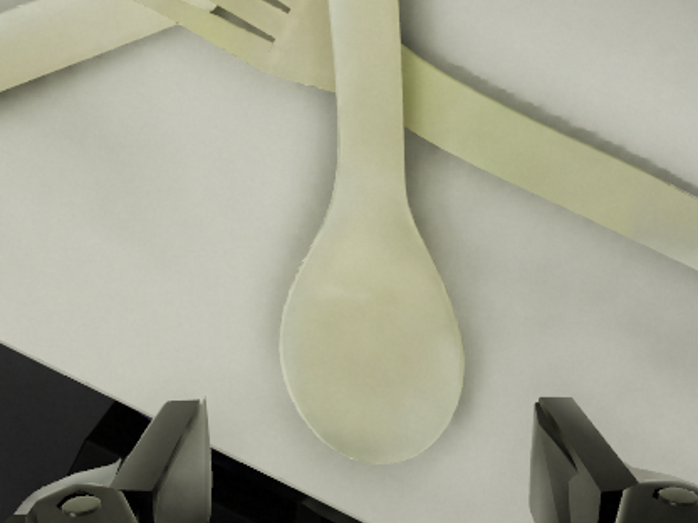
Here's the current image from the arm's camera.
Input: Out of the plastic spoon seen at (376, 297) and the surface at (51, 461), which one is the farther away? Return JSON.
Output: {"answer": "surface at (51, 461)"}
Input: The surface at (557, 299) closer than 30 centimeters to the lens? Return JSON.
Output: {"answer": true}
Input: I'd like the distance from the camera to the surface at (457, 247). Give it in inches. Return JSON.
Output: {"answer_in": 7.1}
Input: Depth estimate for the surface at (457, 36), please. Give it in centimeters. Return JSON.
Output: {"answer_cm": 17.3}
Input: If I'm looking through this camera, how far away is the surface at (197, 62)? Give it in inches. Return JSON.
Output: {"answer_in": 6.9}
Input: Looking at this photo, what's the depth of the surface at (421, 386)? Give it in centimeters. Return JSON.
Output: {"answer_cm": 18.3}
